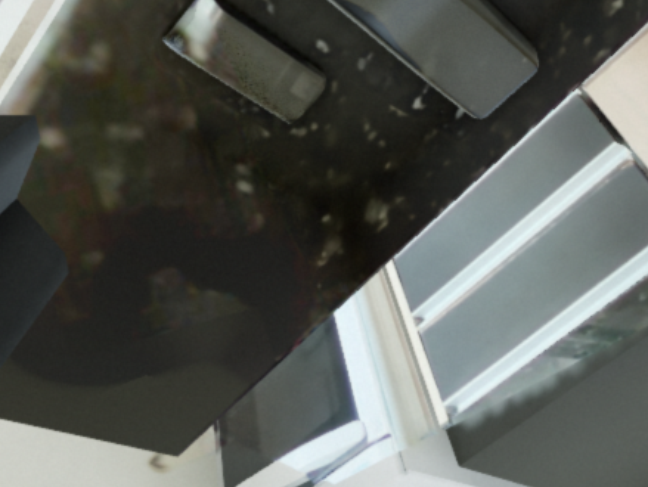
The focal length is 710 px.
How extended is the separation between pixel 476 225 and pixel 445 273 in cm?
10.3

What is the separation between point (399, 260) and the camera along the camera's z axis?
1378 mm

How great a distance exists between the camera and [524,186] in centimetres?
119.6

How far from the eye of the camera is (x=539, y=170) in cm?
118.4

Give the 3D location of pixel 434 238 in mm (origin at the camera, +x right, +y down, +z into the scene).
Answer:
(209, -10, 1323)

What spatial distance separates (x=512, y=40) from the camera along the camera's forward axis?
0.364m

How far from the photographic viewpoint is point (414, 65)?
0.360 m

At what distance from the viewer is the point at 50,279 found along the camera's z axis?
89mm

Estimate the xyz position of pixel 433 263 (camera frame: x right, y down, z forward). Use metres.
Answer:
(0.202, 0.036, 1.301)

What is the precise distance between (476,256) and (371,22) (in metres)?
0.935

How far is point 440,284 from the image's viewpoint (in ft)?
4.155

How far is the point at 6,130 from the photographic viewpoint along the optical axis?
80 mm
